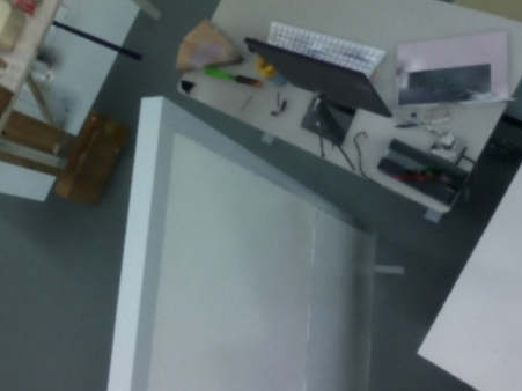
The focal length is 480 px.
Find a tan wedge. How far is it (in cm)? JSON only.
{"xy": [212, 50], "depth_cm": 177.3}
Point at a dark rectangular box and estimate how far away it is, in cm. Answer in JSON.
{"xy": [403, 166], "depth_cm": 142.4}
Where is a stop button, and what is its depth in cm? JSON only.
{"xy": [442, 149], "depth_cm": 138.4}
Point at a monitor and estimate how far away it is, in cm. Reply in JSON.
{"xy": [323, 119], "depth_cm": 133.2}
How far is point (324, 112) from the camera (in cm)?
131.6
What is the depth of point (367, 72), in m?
1.538
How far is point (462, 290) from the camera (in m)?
1.316
